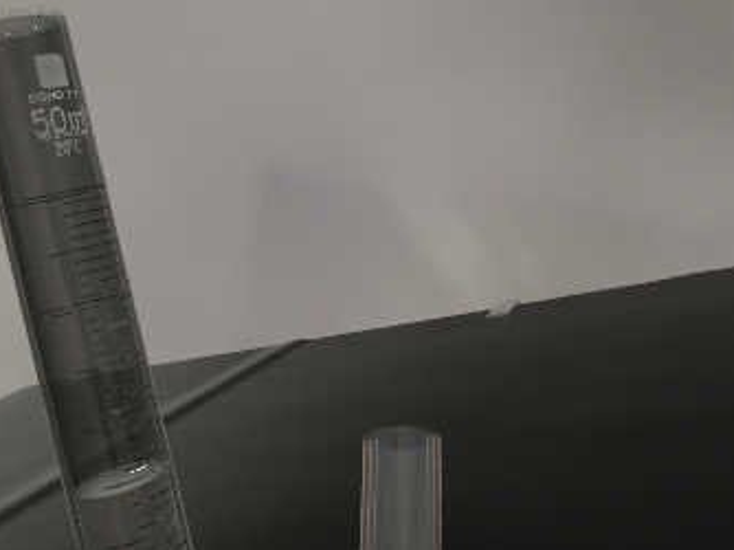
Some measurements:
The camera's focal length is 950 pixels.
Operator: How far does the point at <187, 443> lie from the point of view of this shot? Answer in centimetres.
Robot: I'd say 62.3 cm.
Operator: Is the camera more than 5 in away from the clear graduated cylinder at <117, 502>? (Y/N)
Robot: Y
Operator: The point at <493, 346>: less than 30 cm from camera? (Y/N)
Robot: N
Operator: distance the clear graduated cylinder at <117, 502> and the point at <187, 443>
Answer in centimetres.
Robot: About 39.5 cm apart.
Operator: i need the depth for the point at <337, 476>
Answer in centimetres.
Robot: It's roughly 48.2 cm from the lens.
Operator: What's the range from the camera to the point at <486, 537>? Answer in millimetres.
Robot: 367 mm from the camera.
